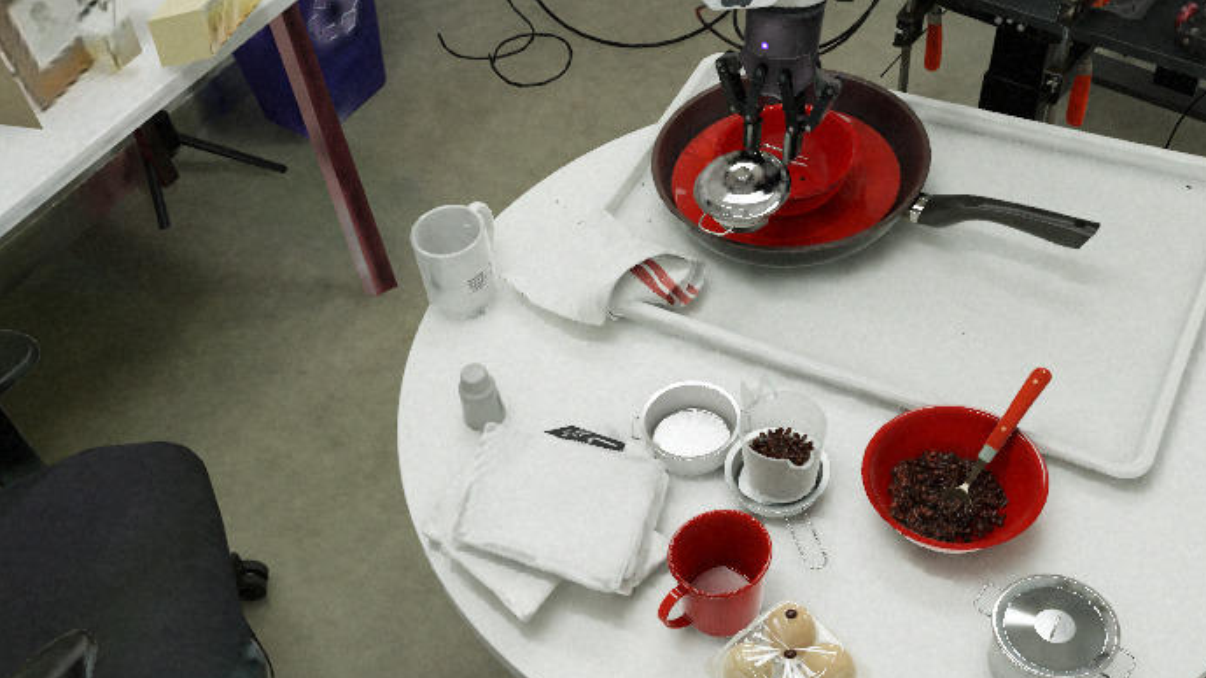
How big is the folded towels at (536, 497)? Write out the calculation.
Physical span: about 17.1 cm
Edges: (470, 478), (643, 529)
Apparent span = sqrt((643 - 470)^2 + (529 - 478)^2) = 180 px
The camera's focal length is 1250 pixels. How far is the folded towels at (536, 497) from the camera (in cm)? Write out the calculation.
Distance = focal length * physical span / apparent span = 1250 * 17.1 / 180 = 118.8 cm
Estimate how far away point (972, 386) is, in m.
1.259
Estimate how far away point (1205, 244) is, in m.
1.324
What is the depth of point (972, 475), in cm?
116.6
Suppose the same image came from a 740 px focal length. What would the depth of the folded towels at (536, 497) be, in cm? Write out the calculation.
Distance = focal length * physical span / apparent span = 740 * 17.1 / 180 = 70.3 cm
